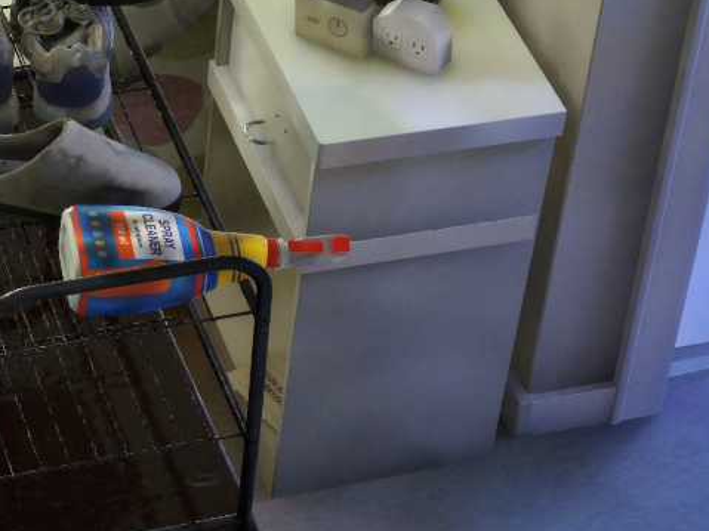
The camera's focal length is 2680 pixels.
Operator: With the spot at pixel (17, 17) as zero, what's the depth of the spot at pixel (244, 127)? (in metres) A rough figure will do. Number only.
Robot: 0.9
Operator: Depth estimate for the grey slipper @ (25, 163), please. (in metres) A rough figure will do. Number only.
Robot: 2.8
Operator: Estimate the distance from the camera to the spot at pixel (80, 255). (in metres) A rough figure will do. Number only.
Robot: 2.6
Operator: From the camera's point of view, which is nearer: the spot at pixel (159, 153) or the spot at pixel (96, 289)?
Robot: spot at pixel (96, 289)
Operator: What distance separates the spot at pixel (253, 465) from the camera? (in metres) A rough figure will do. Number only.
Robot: 2.8
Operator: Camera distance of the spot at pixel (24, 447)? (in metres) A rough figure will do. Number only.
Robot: 2.9
